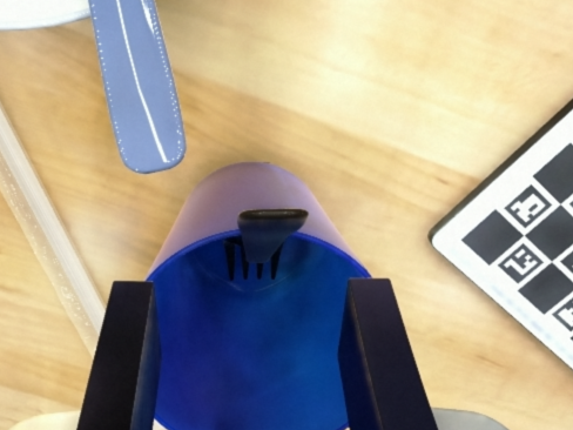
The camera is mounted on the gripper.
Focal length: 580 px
- finger-to-clear plastic strip at (31, 200) gap: 17.0 centimetres
- the spot at pixel (469, 194) horizontal offset from tool tip: Right by 10.1 centimetres
- the fork at (132, 37) distance from fingertips: 8.1 centimetres
- the spot at pixel (489, 163) left/right of gripper: Right
